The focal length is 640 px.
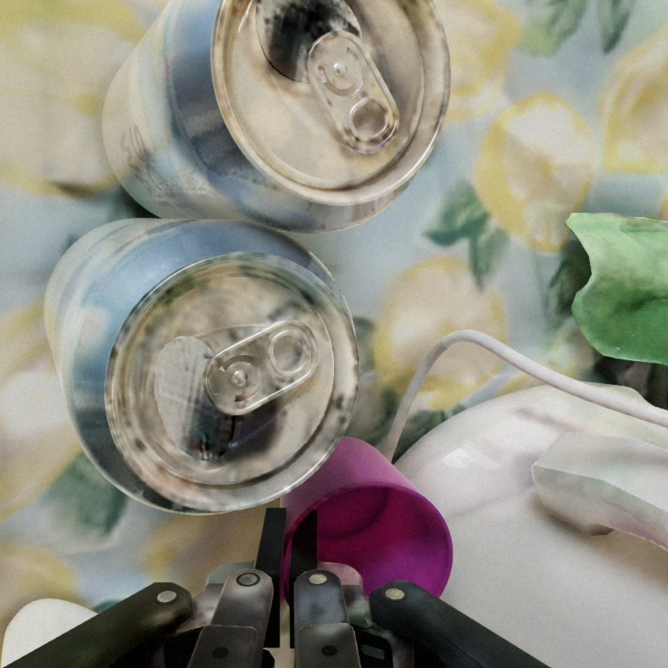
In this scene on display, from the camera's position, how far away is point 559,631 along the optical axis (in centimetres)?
20.2

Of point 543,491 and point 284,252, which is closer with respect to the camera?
point 284,252

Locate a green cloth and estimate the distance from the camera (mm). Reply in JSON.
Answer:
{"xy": [667, 269], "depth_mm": 325}

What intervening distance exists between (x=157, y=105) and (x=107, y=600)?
0.198 meters

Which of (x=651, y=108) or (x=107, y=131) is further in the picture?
(x=651, y=108)

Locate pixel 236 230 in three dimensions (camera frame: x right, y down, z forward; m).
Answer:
(-0.021, -0.022, 0.132)

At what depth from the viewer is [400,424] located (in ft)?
0.898

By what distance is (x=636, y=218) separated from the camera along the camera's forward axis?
1.087 ft

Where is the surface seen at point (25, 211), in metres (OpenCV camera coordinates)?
(-0.105, -0.042, 0.213)

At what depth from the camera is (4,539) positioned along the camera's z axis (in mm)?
228

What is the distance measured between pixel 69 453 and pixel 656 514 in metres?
0.195

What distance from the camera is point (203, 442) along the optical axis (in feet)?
0.425

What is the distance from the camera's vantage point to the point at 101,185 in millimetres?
222

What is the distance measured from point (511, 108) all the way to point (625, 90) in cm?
7.7

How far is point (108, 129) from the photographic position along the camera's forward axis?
198 millimetres

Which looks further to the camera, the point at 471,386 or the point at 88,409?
the point at 471,386

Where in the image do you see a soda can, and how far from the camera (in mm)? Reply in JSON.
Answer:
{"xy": [302, 74], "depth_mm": 126}

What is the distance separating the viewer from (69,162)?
216mm
